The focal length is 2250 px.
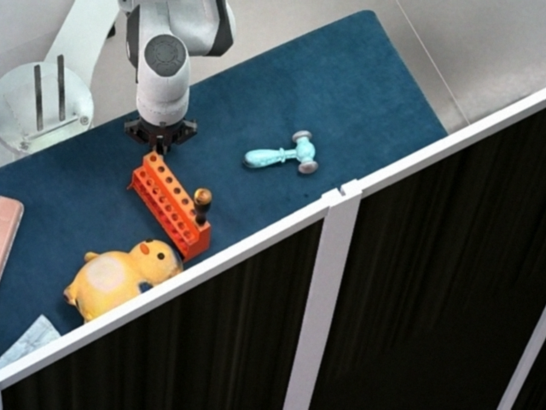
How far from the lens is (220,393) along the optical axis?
320.9 centimetres

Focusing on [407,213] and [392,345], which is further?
[392,345]

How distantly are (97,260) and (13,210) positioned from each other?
0.639 feet

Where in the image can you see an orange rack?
(171, 205)

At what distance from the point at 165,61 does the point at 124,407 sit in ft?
2.74

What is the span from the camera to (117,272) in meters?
3.81

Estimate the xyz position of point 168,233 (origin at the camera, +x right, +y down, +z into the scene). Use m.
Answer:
(-0.183, 0.050, 3.940)

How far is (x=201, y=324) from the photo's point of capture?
114.97 inches

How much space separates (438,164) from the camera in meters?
2.90

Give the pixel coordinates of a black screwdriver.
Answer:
(204,197)

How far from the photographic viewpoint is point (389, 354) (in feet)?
11.53

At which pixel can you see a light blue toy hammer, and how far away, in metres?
[271, 156], 3.993 metres

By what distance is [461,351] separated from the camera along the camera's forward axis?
3.71m

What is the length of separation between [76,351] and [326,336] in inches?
23.03

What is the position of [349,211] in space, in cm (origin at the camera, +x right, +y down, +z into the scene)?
(9.7, 0.8, 285.3)

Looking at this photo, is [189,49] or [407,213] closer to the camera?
[407,213]

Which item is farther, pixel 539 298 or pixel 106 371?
pixel 539 298

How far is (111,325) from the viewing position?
2729mm

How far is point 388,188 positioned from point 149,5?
1016mm

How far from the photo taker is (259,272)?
2.88 metres
